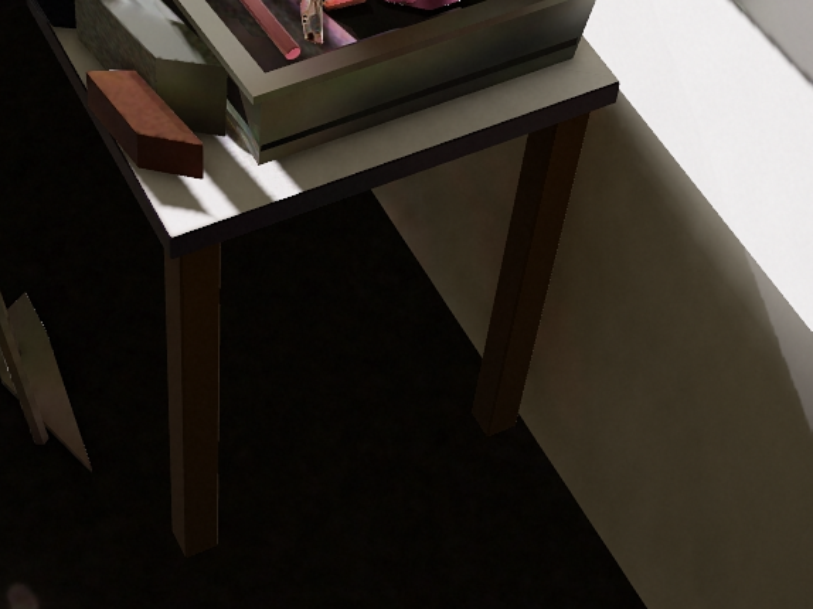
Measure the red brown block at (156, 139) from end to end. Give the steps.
Actual size ≈ 16.3 cm
Opposite edges: (92, 70), (192, 178)
Size in pixels = √((192 - 92)² + (178 - 70)²) = 147 px
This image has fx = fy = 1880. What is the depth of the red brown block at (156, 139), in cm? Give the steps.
Distance from the camera = focal length · actual size / size in pixels = 1880 · 16.3 / 147 = 208.5 cm
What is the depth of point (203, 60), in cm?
200.2
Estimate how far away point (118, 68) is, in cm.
210.8
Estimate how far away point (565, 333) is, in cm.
252.1
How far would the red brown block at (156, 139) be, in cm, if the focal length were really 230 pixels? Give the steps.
Distance from the camera = focal length · actual size / size in pixels = 230 · 16.3 / 147 = 25.5 cm
